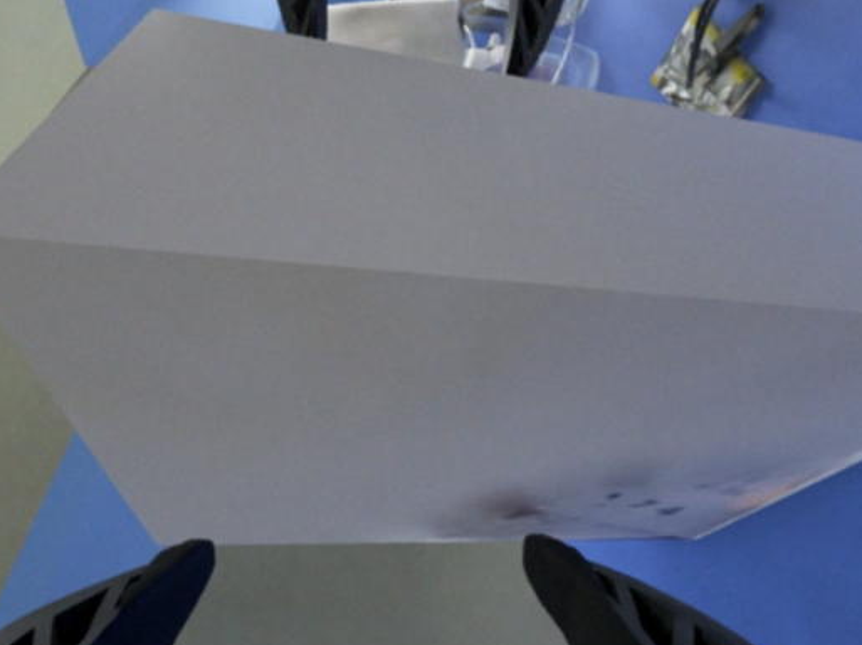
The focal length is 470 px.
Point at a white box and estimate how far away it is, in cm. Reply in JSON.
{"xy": [439, 316], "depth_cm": 10.9}
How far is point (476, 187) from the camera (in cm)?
12.3
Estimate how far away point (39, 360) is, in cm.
11.2
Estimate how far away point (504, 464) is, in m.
0.175
